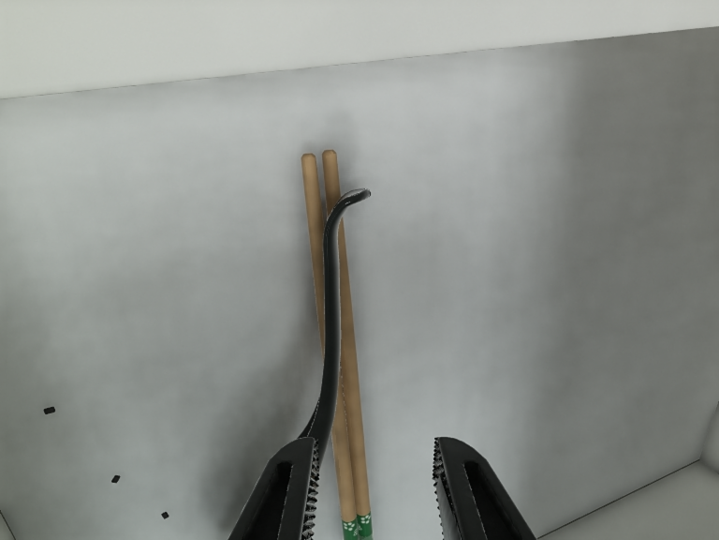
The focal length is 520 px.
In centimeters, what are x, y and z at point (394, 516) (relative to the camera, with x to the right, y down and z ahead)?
(1.7, 11.8, 25.3)

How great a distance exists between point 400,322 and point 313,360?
37 mm

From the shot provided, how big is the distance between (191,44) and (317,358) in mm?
172

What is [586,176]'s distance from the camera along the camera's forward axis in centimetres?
21.3

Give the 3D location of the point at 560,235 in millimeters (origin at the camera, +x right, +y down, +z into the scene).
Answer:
(84, -14, 221)

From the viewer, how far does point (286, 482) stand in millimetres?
88

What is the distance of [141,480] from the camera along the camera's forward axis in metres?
0.187

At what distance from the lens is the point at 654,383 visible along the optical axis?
29.9 centimetres

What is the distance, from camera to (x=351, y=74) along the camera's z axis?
6.22 inches

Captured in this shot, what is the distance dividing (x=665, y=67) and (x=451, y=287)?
120 mm

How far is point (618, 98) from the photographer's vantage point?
203mm

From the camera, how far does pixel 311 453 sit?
92mm

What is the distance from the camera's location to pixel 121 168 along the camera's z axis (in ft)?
0.469

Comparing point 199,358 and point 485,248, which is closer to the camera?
point 199,358

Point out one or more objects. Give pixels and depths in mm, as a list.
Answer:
- black spoon (321, 431): 171 mm

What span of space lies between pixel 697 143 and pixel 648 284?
0.069 meters

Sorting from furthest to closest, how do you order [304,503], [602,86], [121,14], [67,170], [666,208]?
[666,208]
[602,86]
[67,170]
[304,503]
[121,14]

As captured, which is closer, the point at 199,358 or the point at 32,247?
the point at 32,247
